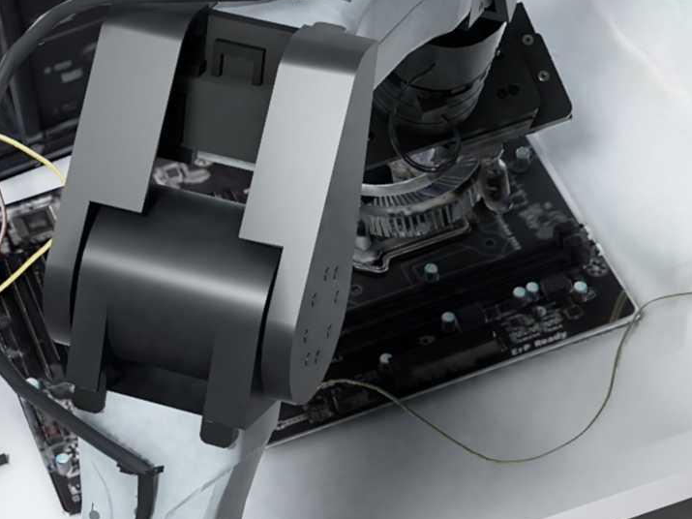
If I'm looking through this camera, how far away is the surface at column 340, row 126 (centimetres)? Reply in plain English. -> Maybe 79.5 centimetres.
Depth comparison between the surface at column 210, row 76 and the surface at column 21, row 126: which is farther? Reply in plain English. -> Looks like the surface at column 21, row 126.
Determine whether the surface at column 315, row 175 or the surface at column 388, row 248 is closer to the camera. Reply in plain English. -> Going with the surface at column 315, row 175.
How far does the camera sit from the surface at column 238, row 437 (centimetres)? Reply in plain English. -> Roughly 82.3 centimetres from the viewpoint.
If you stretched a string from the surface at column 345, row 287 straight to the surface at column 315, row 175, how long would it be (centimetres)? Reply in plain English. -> roughly 6.4 centimetres
